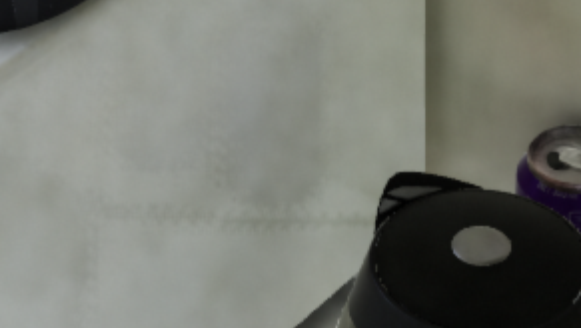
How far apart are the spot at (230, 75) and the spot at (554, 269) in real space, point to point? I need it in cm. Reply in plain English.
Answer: approx 21.6 cm
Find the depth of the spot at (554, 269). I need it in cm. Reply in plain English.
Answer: The camera is 111.8 cm from the spot at (554, 269).
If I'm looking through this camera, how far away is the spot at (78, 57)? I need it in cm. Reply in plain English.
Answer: I'd say 113.0 cm.
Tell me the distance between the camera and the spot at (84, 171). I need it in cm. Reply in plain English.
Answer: About 117.0 cm from the camera.
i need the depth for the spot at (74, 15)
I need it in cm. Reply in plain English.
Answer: 112.8 cm from the camera.
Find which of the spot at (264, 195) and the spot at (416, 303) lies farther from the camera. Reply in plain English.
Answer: The spot at (264, 195).
